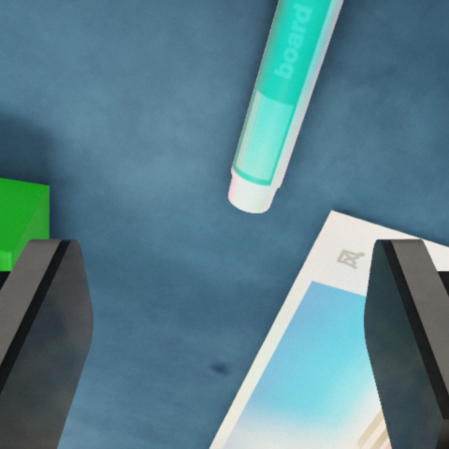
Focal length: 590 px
Operator: How far across, left or right, is the teal marker at pixel (278,125) from the jaws, in millimetres?
Robot: right by 12
Operator: How far must I translate sideways so my jaws align with the point at (327,412), in millimetres?
Robot: right by 37
Operator: Check the distance from my fingertips to the point at (311,408). Report lengths in millimetres. Just the number.
Robot: 169
Operator: From the tips of the fingers, how far forward along the approach axis is the teal marker at pixel (278,125), in millimetres? Just the number.
Robot: 78
Operator: In the approach direction, what's the distance between the fingertips and the point at (327,412), in millimetres? Just the number.
Robot: 92
